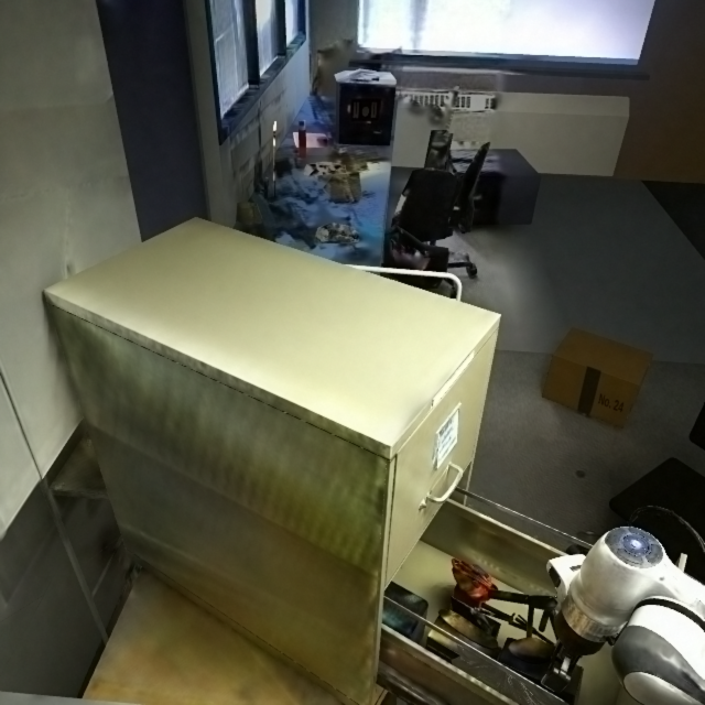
the beige file cabinet at (271, 431) z-depth (cm):
93
the spot at (683, 588)-to-small black tripod at (534, 602) depth gap (cm):
28
nearest pick (the spot at (143, 544), the paper note at (445, 447)):
paper note at (445, 447)
